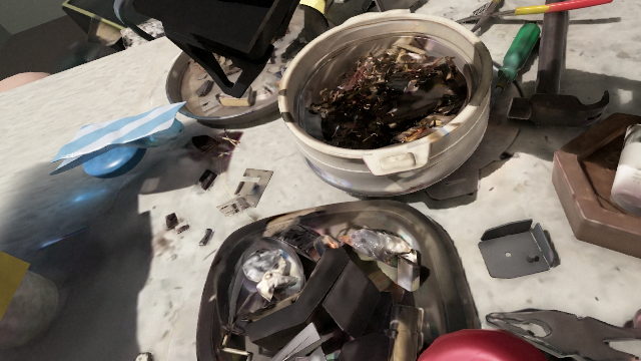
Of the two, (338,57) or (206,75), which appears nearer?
(338,57)

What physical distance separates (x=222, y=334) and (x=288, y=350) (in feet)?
0.206

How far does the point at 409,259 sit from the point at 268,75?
1.064 ft

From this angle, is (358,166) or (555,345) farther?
(358,166)

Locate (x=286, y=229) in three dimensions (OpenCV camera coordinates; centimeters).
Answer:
(-3.0, 4.3, 31.5)

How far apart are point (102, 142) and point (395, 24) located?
315 mm

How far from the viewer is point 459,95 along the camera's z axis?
0.984 feet

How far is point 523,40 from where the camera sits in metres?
0.367

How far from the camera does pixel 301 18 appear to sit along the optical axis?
1.753 ft

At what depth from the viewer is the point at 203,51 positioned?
24.8 centimetres

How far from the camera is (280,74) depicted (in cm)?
48.1

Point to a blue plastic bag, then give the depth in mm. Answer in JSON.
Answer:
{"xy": [98, 160], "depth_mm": 439}

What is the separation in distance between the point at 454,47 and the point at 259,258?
0.879 feet

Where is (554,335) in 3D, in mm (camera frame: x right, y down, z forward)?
(149, 99, 228)

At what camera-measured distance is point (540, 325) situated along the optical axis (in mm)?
243

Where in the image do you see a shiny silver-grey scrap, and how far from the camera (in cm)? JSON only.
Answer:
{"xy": [378, 247], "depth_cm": 28.6}

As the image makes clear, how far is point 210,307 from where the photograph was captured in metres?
0.284

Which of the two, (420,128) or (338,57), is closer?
(420,128)

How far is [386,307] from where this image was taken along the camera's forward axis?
26.6 centimetres
